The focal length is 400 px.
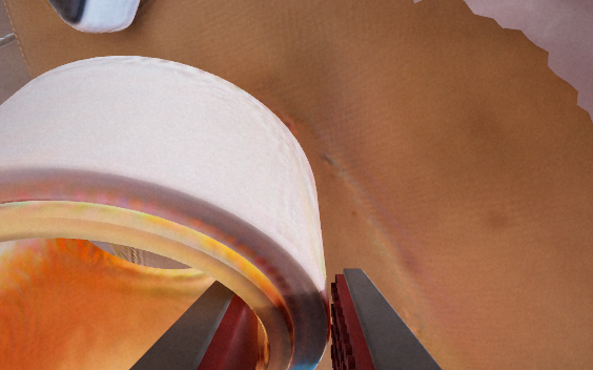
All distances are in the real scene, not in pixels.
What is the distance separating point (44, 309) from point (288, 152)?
79 millimetres

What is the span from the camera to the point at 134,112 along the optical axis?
7.6 cm

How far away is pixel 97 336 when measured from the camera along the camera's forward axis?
118mm

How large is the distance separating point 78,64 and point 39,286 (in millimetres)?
61

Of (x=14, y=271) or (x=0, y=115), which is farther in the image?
(x=14, y=271)

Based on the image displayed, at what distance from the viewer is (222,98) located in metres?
0.093

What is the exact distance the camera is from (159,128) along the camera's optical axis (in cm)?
7.4

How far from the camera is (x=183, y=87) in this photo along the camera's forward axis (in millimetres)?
89

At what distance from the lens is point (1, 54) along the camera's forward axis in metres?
0.924

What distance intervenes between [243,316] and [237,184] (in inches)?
0.97

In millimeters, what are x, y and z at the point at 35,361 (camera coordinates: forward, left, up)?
(104, 66, -45)

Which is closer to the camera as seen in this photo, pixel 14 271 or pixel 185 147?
pixel 185 147

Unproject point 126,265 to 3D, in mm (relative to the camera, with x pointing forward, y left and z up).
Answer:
(137, 57, -27)

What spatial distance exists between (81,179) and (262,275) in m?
0.034

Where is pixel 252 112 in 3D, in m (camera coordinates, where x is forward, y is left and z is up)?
(0.098, 0.011, 0.017)

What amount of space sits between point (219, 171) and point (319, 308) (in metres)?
0.036

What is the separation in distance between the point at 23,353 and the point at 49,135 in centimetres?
6.7

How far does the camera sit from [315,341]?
9.3 cm

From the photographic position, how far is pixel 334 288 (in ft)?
0.297

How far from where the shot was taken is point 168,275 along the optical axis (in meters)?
0.139

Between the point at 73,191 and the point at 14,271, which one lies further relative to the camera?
the point at 14,271
